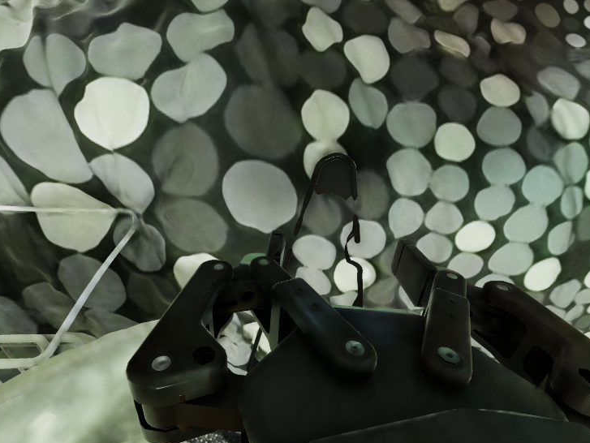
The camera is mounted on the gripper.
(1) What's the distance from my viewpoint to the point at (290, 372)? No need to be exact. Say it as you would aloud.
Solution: Three inches
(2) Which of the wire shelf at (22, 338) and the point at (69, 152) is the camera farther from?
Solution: The point at (69, 152)
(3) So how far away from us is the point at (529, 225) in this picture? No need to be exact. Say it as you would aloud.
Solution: Twelve inches
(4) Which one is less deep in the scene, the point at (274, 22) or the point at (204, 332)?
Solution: The point at (204, 332)
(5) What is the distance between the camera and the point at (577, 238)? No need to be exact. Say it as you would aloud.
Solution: Twelve inches
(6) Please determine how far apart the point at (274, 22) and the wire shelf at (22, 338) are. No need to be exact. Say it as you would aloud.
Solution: Fifteen inches
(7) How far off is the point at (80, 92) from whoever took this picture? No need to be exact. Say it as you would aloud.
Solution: Twelve inches
